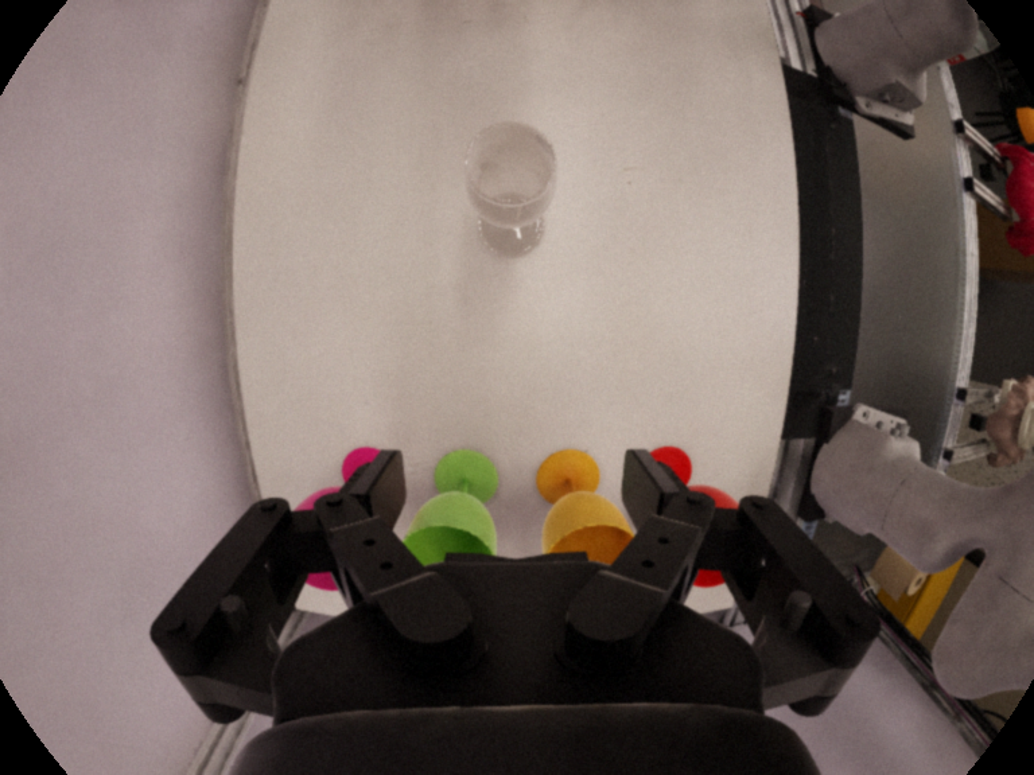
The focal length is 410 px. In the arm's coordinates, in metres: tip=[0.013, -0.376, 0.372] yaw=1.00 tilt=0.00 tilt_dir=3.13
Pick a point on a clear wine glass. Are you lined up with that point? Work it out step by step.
Clear wine glass: pixel (520, 179)
Going straight down, the gripper lands at: (512, 352)
Error right in the image ≈ 0.007 m
Error up in the image ≈ 0.152 m
Image right, in the arm's axes = (cos(yaw), sin(yaw)) = (cos(1.00), sin(1.00)) = (0.540, 0.841)
Image up, in the arm's axes = (-sin(yaw), cos(yaw)) = (-0.841, 0.540)
Move = error right × image right + error up × image up = 0.007 × (0.540, 0.841) + 0.152 × (-0.841, 0.540) = (-0.124, 0.088) m
Target = tip + move = (0.013, -0.376) + (-0.124, 0.088) = (-0.111, -0.288) m
Distance to move = √((-0.124)² + 0.088²) = 0.152 m
Lined up (within 0.02 m)? 0.152 ≥ 0.02, so no
